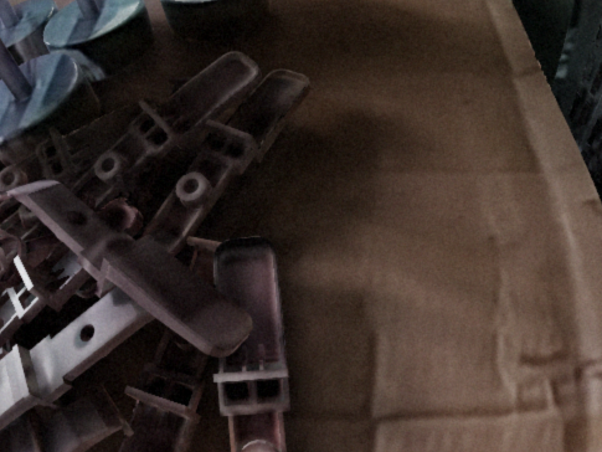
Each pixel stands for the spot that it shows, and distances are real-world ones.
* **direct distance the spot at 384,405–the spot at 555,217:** 95 mm
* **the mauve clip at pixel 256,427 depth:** 122 mm
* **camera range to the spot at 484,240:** 157 mm
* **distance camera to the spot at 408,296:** 150 mm
